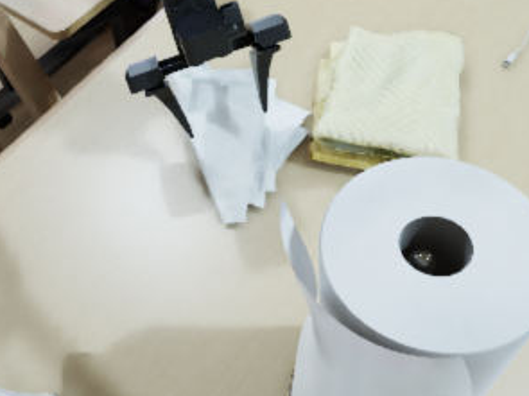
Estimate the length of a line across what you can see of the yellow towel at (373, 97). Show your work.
Physical span ≈ 17.7 cm
Opposite edges: (312, 94), (458, 102)
Span in pixels = √((458 - 312)² + (102 - 94)²) = 146 px
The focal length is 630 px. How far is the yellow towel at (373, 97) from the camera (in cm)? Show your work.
Depth = focal length · physical span / span in pixels = 630 · 17.7 / 146 = 76.4 cm
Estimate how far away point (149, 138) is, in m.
0.816
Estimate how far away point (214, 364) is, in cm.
64.7
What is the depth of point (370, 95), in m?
0.759
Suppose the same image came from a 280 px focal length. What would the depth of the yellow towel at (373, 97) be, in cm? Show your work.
Depth = focal length · physical span / span in pixels = 280 · 17.7 / 146 = 33.9 cm
